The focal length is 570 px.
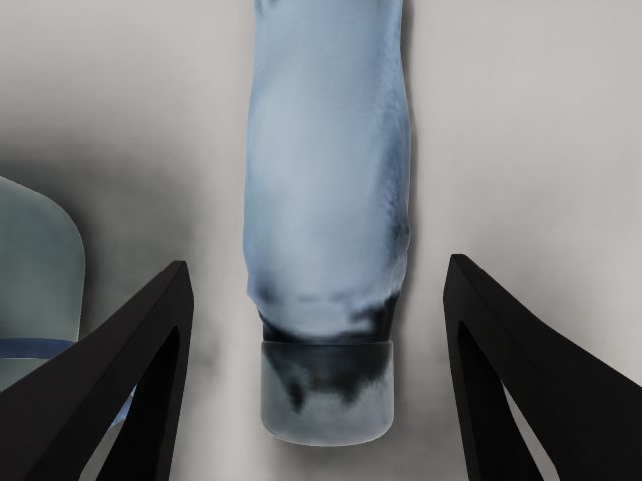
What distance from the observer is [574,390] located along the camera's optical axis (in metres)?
0.08

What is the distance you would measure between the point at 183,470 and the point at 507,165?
175 mm

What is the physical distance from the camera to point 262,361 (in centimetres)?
19.1

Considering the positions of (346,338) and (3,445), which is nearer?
(3,445)

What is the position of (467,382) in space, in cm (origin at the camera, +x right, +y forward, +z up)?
(3.0, 11.5, -2.9)

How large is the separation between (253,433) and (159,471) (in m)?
0.11

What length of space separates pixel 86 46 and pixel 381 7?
0.13 m

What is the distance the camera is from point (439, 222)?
0.23 meters

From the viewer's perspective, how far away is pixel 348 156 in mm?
179

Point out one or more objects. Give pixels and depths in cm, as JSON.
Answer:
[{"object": "light blue folded umbrella", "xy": [332, 55], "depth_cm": 18.2}]

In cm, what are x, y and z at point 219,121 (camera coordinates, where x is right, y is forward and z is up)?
(-4.2, 23.3, 4.9)

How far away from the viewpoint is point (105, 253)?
23.2cm

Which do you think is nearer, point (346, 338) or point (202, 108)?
point (346, 338)

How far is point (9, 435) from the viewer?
71 mm

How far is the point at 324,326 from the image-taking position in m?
0.18

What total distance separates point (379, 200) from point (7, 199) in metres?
0.12

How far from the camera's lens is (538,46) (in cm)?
22.8
